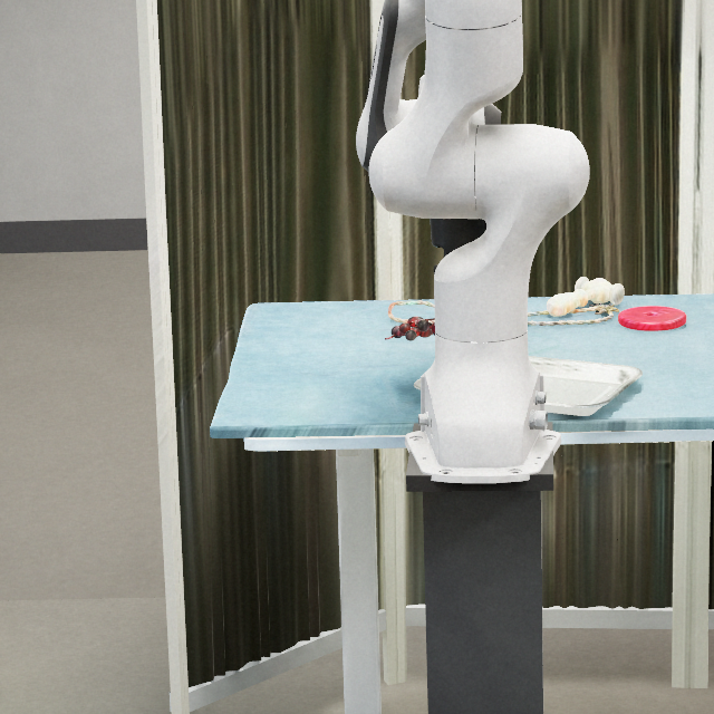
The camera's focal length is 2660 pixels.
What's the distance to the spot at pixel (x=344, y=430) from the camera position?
3.33 m
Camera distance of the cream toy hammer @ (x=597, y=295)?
3.84 m
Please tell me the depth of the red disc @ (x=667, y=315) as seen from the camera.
3.74 m
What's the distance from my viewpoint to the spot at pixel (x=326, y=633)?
4.24 m
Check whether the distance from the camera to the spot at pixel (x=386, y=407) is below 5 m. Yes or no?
yes
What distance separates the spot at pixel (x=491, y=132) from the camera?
3.08 m
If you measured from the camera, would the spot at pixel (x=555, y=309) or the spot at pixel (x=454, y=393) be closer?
the spot at pixel (x=454, y=393)
